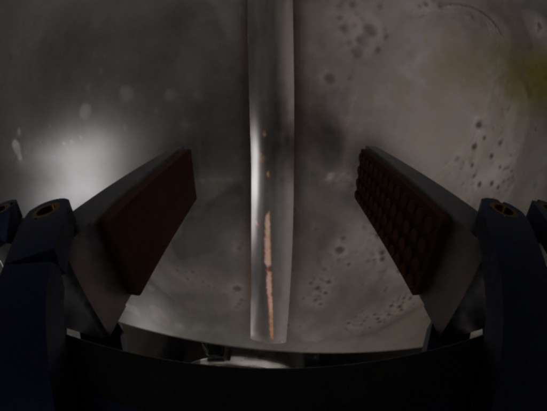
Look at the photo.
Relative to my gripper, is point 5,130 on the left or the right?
left
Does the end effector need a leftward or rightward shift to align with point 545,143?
right
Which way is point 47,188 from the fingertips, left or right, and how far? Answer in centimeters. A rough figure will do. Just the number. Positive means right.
-13
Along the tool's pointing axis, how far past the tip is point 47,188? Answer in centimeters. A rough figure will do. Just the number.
1
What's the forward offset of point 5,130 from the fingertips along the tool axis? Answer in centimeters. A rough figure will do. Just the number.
1
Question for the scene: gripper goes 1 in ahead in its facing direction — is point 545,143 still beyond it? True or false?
false
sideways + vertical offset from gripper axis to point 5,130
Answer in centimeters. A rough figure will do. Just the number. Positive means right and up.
[-17, 3]
